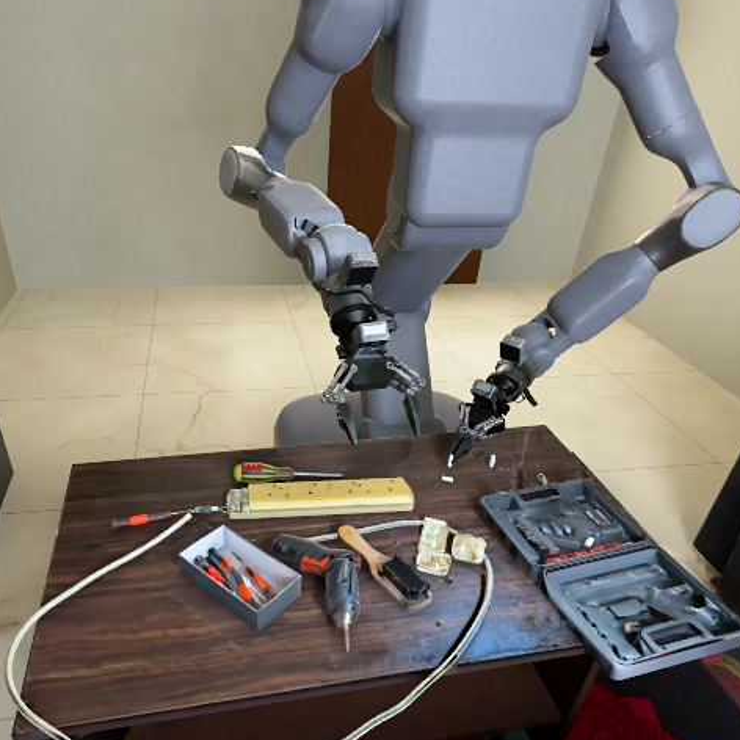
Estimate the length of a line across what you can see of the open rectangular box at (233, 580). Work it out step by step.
True size ≈ 9.4 cm
Endpoints: (218, 601), (258, 548)
Size in the image = √((258 - 218)² + (601 - 548)²) = 66 px
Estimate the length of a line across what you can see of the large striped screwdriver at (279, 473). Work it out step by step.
True size ≈ 18.9 cm
Endpoints: (233, 473), (341, 473)
Size in the image = 341 - 233 = 108 px
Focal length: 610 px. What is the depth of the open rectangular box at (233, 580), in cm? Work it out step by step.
Depth = focal length · true size / size in the image = 610 · 9.4 / 66 = 86.9 cm
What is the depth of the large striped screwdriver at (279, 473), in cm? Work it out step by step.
Depth = focal length · true size / size in the image = 610 · 18.9 / 108 = 106.8 cm
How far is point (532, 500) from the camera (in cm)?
100.5
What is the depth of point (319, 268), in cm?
88.1
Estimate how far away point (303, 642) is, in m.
0.792
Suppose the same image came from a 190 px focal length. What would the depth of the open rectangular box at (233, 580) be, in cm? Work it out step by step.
Depth = focal length · true size / size in the image = 190 · 9.4 / 66 = 27.1 cm
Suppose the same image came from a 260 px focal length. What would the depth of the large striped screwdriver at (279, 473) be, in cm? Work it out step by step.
Depth = focal length · true size / size in the image = 260 · 18.9 / 108 = 45.5 cm
